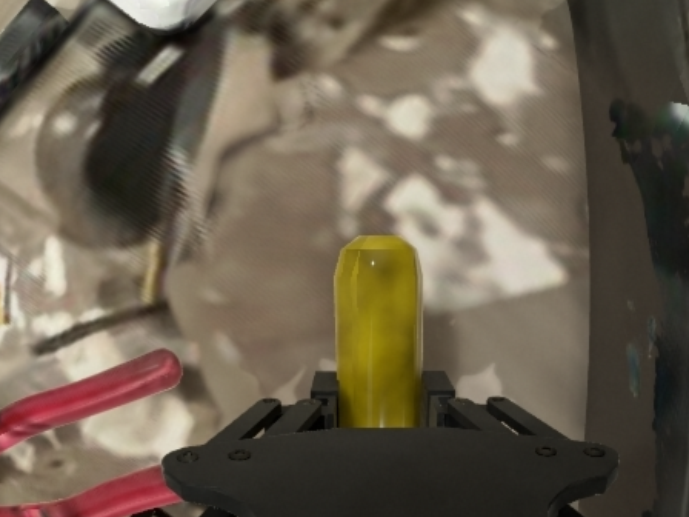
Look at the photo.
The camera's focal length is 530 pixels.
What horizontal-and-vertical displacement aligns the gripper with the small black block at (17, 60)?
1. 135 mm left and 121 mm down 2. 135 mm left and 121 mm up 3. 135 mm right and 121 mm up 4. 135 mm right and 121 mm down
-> 2
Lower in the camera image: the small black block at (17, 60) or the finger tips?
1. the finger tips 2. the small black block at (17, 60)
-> 1
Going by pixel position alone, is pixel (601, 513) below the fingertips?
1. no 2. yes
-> 2
